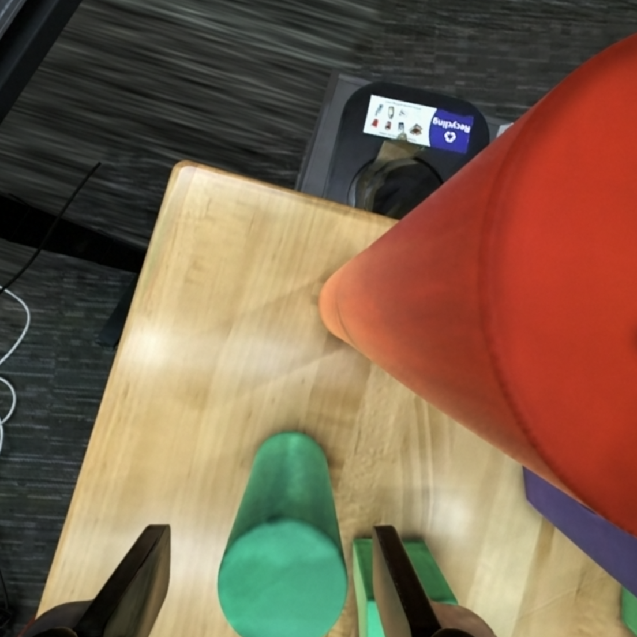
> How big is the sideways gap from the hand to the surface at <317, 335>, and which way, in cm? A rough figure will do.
2 cm right.
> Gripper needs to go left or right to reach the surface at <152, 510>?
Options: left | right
left
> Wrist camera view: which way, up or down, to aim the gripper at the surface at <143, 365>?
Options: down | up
up
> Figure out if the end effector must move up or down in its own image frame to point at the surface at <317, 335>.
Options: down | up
up
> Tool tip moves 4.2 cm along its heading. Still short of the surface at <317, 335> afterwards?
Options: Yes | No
Yes
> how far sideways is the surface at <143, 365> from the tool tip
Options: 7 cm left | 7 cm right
7 cm left
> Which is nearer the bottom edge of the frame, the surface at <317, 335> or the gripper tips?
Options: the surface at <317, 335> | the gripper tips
the gripper tips
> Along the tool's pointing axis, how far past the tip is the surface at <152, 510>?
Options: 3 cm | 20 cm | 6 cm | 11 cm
6 cm
